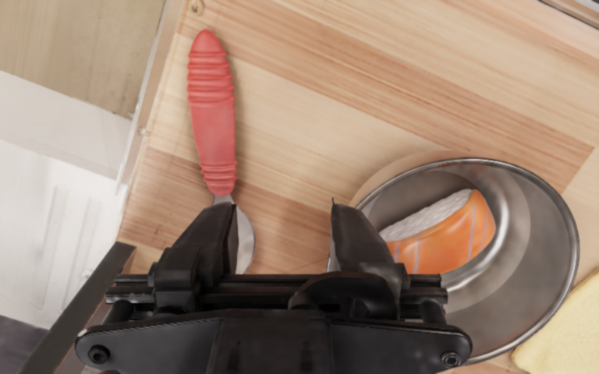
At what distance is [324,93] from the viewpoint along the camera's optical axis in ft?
0.72

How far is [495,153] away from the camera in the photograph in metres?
0.23

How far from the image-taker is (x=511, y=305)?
0.24 meters

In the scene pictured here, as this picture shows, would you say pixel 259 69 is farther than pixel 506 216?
No

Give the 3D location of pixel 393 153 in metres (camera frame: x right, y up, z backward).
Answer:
(0.049, 0.017, -0.233)

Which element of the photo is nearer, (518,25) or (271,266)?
(518,25)

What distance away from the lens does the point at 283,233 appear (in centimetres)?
25.3

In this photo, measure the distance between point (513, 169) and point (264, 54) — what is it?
0.402 feet

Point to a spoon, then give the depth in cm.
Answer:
(211, 101), 21.0 cm

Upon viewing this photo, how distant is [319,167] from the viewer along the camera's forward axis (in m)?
0.24

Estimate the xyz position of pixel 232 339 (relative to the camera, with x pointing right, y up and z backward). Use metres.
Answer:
(-0.015, -0.035, -0.103)

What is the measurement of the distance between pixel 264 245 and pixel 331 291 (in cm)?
14.1

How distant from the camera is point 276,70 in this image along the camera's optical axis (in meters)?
0.22

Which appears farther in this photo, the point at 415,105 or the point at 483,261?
the point at 483,261

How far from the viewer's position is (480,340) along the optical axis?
23.5cm

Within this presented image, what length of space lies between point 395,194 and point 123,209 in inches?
5.89

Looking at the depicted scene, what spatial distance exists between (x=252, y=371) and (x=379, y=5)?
0.559ft

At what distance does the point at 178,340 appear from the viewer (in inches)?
4.42
